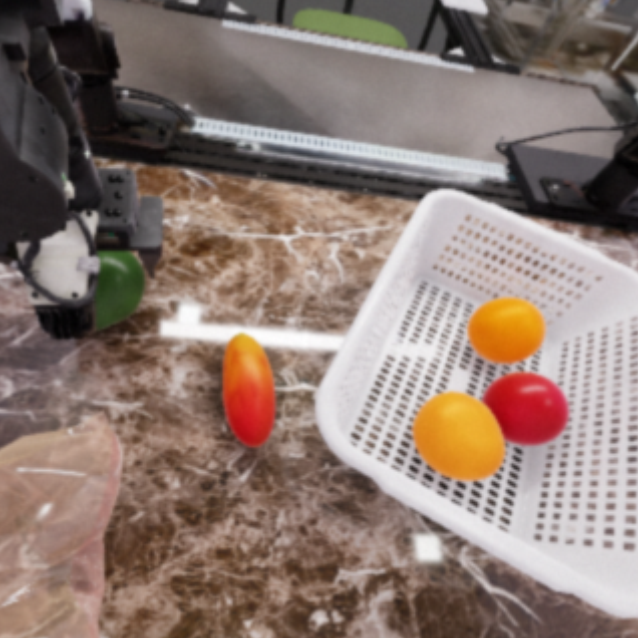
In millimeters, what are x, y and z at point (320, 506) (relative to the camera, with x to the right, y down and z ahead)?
(-2, 174, 322)

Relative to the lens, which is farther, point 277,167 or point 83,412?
point 277,167

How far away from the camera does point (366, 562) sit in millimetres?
304

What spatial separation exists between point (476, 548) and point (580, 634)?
4.06 inches

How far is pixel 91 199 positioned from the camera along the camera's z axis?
0.27 meters

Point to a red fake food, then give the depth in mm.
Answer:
(520, 410), 351 mm

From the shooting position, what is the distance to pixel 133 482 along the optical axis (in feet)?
0.97

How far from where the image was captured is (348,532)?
315 mm

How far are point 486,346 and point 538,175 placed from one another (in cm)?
43.2

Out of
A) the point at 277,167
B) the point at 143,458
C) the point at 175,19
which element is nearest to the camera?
the point at 143,458

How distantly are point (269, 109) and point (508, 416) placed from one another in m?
0.61

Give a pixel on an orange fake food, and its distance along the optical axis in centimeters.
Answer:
(524,332), 39.7 centimeters

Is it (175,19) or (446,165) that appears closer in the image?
(446,165)

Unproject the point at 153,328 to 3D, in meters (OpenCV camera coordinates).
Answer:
(-0.184, 0.012, 0.387)

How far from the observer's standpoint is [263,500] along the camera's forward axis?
1.029ft

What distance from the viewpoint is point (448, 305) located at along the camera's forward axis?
0.49 metres

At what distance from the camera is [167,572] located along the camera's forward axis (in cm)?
26.6

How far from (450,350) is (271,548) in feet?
0.96

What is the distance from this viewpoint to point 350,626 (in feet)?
0.90

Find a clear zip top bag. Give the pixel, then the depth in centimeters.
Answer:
(5, 600), 16.1 centimeters
